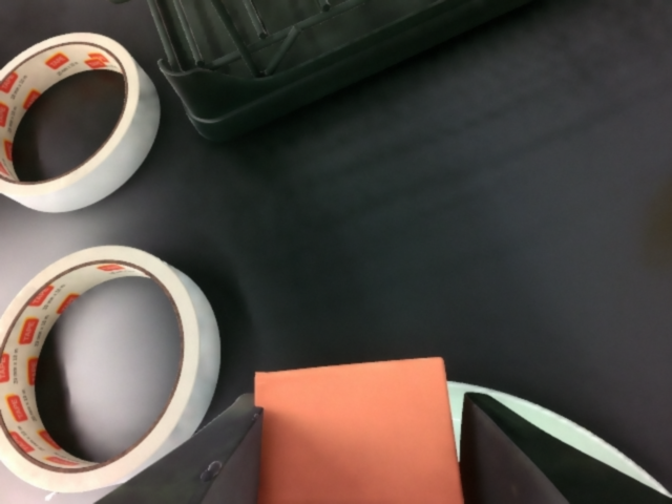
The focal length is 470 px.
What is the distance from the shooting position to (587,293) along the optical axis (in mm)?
171

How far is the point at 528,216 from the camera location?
184mm

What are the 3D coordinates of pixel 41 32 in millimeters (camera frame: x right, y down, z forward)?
(-169, -126, 269)

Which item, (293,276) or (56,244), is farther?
(56,244)

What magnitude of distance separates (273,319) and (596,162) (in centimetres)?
14.3

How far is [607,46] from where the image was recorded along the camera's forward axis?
0.201 metres

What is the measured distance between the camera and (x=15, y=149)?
0.801 feet

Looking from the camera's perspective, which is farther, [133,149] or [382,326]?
[133,149]

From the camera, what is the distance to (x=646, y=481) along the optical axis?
5.21 inches

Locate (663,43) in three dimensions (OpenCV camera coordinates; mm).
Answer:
(137, -87, 197)

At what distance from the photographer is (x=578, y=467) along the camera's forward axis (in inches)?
2.38

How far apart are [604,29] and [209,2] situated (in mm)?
185

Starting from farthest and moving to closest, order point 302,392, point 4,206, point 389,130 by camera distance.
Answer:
point 4,206, point 389,130, point 302,392

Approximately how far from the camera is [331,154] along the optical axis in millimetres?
209

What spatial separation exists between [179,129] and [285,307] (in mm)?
106

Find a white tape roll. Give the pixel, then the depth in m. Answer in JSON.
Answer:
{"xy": [176, 419], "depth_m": 0.164}

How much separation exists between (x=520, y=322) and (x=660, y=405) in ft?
0.164

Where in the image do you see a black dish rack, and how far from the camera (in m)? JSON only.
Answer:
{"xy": [332, 13], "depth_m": 0.193}

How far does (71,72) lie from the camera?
0.252 meters
